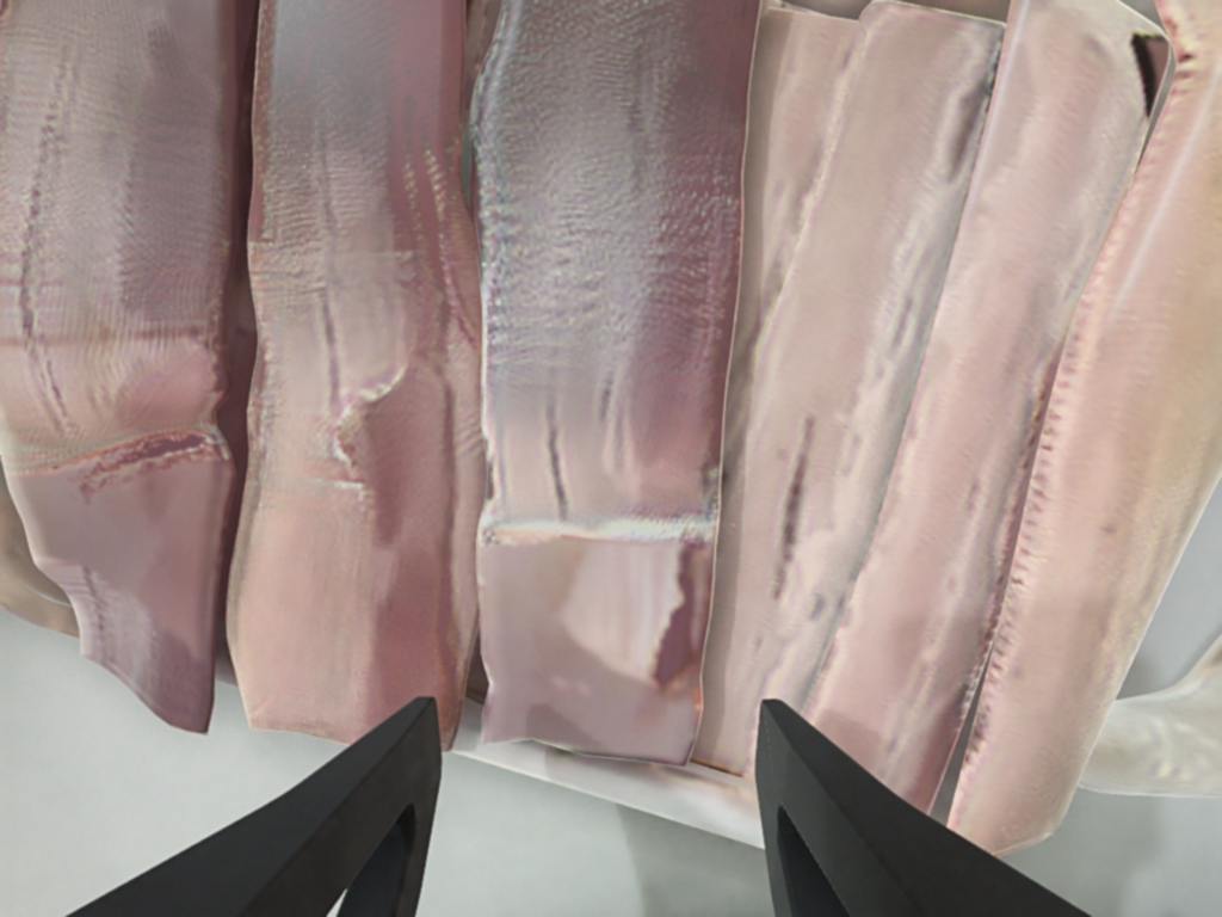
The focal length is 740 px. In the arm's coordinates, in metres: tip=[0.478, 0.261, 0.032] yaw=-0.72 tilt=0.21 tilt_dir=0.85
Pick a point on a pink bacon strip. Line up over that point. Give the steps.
Pink bacon strip: at (346, 293)
Spot straight below the gripper: (601, 663)
Gap right in the picture ≈ -0.044 m
Gap up in the picture ≈ 0.067 m
Picture right, in the arm's axes = (cos(yaw), sin(yaw)) = (cos(-0.72), sin(-0.72)) = (0.752, -0.659)
Picture up, in the arm's axes = (-sin(yaw), cos(yaw)) = (0.659, 0.752)
Move = gap right × picture right + gap up × picture up = -0.044 × (0.752, -0.659) + 0.067 × (0.659, 0.752) = (0.011, 0.079) m
Target = tip + move = (0.478, 0.261) + (0.011, 0.079) = (0.489, 0.340) m
Length of the move = √(0.011² + 0.079²) = 0.080 m
Lined up to begin with (within 0.02 m)? 0.080 ≥ 0.02, so no
